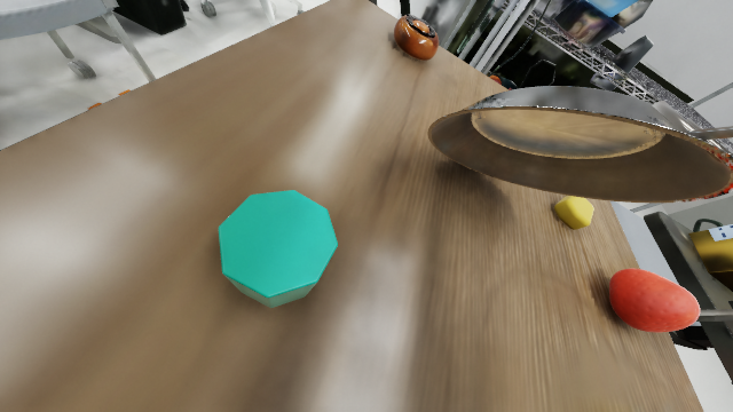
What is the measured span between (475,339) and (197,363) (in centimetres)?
13.6

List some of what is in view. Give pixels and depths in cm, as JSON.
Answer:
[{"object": "teal octagonal prism", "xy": [266, 230], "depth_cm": 7.2}, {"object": "red rounded toy", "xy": [664, 307], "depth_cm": 14.8}, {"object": "silver pan", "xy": [638, 152], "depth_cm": 12.0}]

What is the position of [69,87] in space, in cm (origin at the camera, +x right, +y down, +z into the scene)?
(-112.1, -44.7, 79.9)

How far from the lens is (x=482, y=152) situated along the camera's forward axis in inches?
7.39

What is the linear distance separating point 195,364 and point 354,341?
0.063 meters

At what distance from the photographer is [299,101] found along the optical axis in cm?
16.8

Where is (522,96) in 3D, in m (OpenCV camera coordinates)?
(0.070, -0.049, 0.094)

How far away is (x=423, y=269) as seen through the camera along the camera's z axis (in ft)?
0.439

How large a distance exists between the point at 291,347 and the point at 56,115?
50.83 inches

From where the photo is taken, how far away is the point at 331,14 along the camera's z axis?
0.853 ft

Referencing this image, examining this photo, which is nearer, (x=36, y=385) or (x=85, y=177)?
(x=36, y=385)

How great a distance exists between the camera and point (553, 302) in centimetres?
15.9

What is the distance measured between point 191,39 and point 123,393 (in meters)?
1.665

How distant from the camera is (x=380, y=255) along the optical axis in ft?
0.420

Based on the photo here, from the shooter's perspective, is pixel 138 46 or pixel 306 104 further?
pixel 138 46

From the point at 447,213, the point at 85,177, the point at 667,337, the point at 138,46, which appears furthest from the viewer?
the point at 138,46

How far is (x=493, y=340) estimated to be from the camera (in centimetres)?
12.7

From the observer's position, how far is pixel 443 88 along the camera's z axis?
270 millimetres
